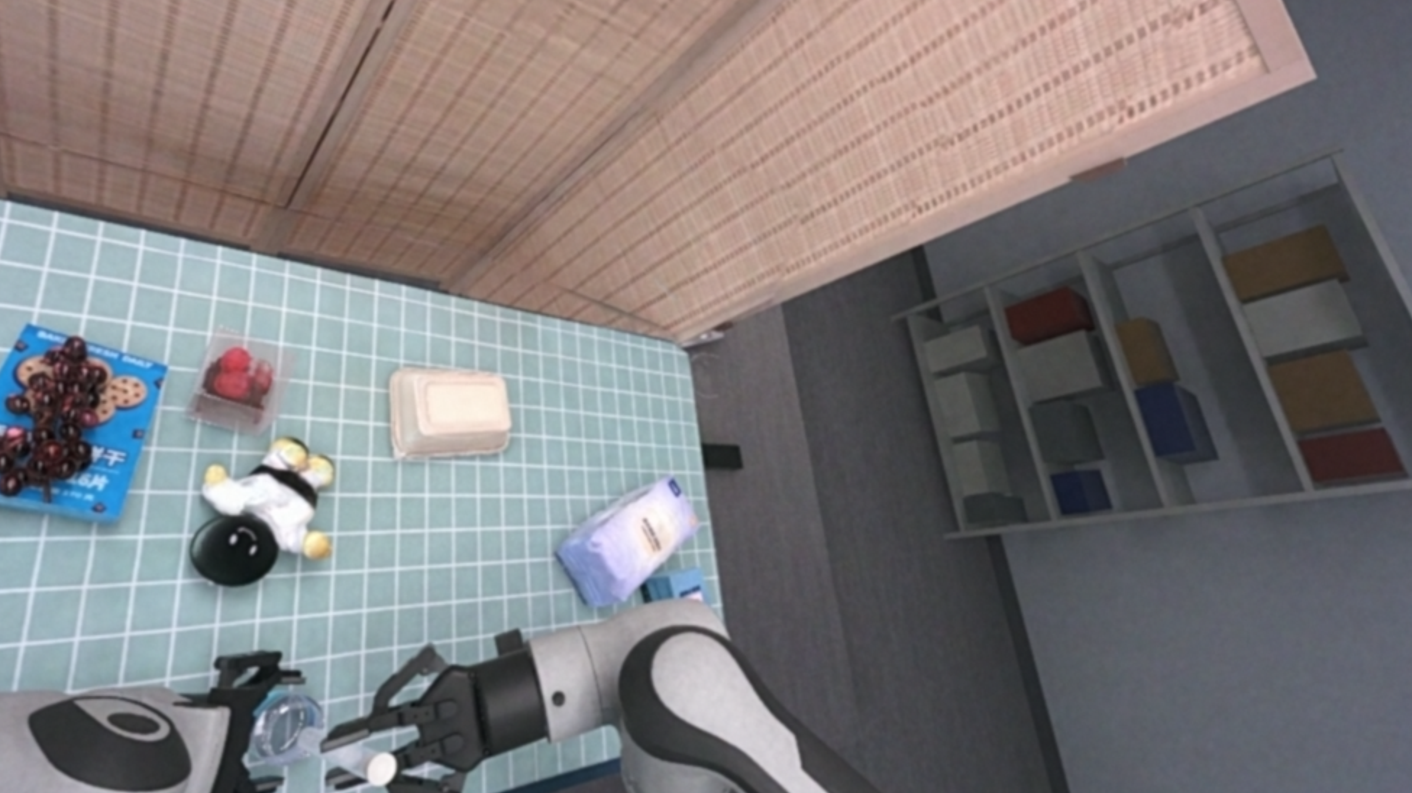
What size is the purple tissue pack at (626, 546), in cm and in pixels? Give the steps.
True size ≈ 22.8 cm
Edge pixels: (570, 582), (690, 506)
Size in the image = sqrt((690 - 570)^2 + (582 - 506)^2) = 142 px
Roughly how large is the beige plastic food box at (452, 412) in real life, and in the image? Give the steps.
True size ≈ 15.9 cm
Edge pixels: (393, 412), (509, 412)
Size in the image = 509 - 393 = 116 px
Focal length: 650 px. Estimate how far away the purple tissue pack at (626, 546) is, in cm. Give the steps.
Distance = focal length * true size / size in the image = 650 * 22.8 / 142 = 104.4 cm
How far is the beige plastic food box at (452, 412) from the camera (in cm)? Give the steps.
Distance = focal length * true size / size in the image = 650 * 15.9 / 116 = 89.1 cm
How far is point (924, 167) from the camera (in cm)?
101.1
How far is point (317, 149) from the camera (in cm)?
124.6
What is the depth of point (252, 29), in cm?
98.4
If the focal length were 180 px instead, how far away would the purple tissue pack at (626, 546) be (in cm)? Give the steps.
Distance = focal length * true size / size in the image = 180 * 22.8 / 142 = 28.9 cm
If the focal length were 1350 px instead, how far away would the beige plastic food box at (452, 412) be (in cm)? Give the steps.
Distance = focal length * true size / size in the image = 1350 * 15.9 / 116 = 185.0 cm
